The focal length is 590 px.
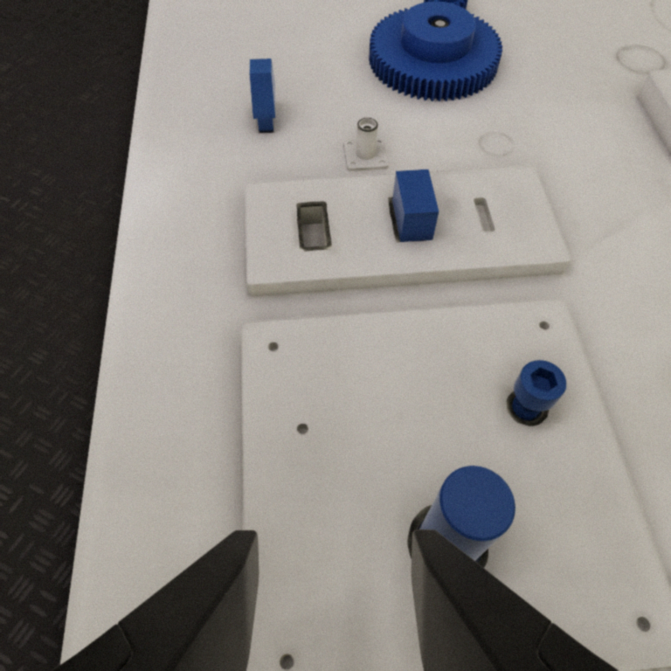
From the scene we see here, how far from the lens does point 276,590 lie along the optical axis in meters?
0.152

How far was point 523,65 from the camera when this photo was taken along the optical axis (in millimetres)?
284

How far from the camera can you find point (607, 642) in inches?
5.74

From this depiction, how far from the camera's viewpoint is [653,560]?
0.156 m

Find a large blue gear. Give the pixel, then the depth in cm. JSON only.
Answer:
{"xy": [462, 65], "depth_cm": 26.8}

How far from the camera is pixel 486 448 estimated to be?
0.172m

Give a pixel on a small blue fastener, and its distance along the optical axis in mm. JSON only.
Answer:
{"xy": [533, 385], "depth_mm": 168}

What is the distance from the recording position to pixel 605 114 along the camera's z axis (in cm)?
26.5

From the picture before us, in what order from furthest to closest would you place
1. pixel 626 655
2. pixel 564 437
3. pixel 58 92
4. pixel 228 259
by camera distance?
pixel 58 92
pixel 228 259
pixel 564 437
pixel 626 655

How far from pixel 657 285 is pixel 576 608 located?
0.123 meters

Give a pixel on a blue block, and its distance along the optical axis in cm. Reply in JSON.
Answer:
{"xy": [265, 112], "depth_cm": 24.7}

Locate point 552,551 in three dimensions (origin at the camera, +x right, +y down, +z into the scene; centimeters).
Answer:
(5.8, 5.8, 15.7)

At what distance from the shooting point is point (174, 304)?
21.0 centimetres

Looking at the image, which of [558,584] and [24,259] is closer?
[558,584]

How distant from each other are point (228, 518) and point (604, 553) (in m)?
0.104

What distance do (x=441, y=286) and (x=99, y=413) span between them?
0.125 m

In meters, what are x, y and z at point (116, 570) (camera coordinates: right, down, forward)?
(-0.061, 0.065, 0.163)

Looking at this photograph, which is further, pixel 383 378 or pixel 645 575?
pixel 383 378

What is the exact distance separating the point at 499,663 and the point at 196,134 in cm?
24.2

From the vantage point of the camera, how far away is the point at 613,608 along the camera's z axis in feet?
0.492
